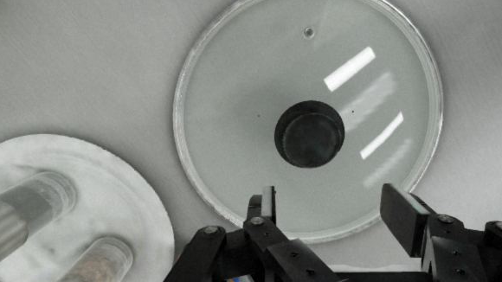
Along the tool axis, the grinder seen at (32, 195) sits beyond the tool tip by eight centimetres.
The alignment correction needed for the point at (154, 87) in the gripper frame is fourteen centimetres left and five centimetres up.
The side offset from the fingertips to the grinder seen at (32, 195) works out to twenty-five centimetres left.
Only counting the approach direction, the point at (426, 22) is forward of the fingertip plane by twelve centimetres.
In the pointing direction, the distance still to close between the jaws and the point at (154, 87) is twelve centimetres.
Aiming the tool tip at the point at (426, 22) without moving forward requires ten centimetres right and ten centimetres up.
